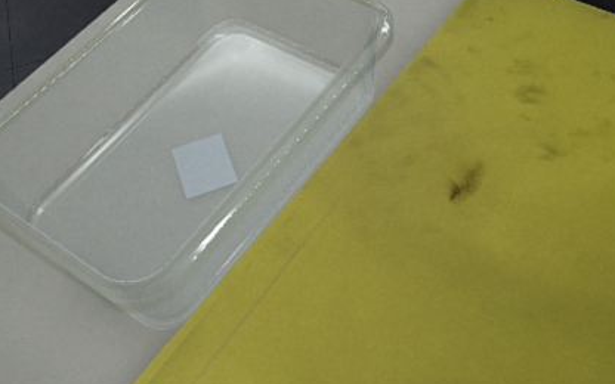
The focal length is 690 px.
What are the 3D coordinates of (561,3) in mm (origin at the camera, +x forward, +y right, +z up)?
(433, 158, 117)

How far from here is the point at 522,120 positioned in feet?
1.26

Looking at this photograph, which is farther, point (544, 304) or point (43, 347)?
point (43, 347)

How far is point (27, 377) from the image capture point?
35.3cm

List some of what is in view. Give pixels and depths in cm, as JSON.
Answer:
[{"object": "clear container", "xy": [178, 204], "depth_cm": 38.8}]

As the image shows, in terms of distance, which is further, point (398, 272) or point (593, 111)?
point (593, 111)

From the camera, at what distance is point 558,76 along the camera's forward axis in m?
0.40

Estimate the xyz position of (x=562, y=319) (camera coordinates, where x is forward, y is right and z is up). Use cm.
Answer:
(31.8, 11.8, -5.9)

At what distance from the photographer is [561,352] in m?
0.31

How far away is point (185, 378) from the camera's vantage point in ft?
1.05

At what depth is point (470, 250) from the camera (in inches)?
13.49

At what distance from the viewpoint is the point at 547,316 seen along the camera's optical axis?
1.048 feet

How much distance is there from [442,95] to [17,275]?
0.26 metres

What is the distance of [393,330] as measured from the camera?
323 millimetres

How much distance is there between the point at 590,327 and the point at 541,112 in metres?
0.13

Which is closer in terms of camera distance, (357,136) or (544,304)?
(544,304)

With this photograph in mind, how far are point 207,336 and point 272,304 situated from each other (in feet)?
0.11

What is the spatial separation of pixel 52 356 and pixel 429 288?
0.20m
